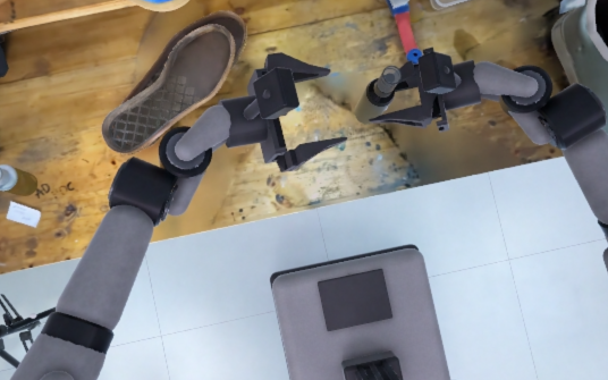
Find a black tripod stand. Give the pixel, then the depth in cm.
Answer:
[1, 329], 109.0 cm

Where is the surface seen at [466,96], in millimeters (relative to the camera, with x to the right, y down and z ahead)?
(208, -119, 631)

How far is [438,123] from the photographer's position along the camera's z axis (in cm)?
62.9

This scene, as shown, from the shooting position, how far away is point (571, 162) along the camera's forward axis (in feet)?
2.028

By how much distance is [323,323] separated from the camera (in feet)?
4.740

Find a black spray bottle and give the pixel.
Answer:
[376,100]

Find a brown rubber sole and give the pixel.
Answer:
(159, 108)

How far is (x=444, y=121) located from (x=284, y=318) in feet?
3.200

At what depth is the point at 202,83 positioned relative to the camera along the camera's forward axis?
2.540 ft

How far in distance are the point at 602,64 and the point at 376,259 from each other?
0.870 m

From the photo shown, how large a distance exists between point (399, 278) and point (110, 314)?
3.633ft

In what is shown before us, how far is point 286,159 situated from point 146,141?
266 mm

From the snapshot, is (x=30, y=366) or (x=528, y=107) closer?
(x=30, y=366)

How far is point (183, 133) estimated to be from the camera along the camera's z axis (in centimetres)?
53.6

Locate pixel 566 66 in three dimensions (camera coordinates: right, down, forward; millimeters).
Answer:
(426, -200, 805)

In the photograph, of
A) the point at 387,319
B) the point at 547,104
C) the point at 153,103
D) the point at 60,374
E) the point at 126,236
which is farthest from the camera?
the point at 387,319

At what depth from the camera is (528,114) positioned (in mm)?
611

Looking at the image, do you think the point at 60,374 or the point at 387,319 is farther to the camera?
the point at 387,319

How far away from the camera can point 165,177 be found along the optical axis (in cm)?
52.7

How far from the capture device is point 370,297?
56.97 inches
